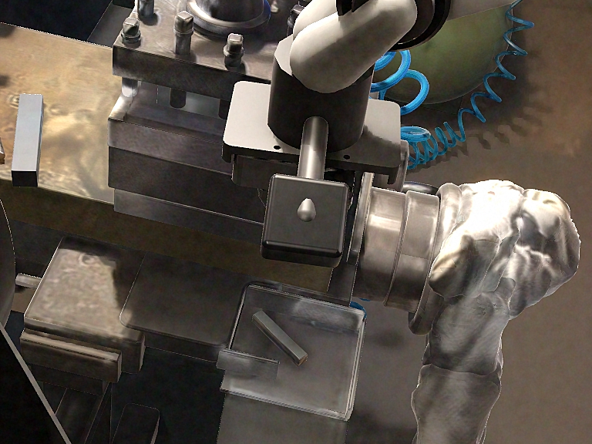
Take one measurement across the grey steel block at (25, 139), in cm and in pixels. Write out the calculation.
True span ≈ 2.2 cm
Edge pixels: (14, 139), (41, 141)
Span in the image = √((41 - 14)² + (141 - 139)²) = 27 px
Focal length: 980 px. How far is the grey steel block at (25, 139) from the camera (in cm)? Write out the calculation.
Distance from the camera = focal length · true span / span in the image = 980 · 2.2 / 27 = 79.9 cm
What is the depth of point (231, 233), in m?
0.80
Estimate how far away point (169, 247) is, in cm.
83.3
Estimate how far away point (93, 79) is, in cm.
92.7
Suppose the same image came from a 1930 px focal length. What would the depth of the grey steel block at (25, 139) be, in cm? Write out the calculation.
Distance from the camera = focal length · true span / span in the image = 1930 · 2.2 / 27 = 157.3 cm
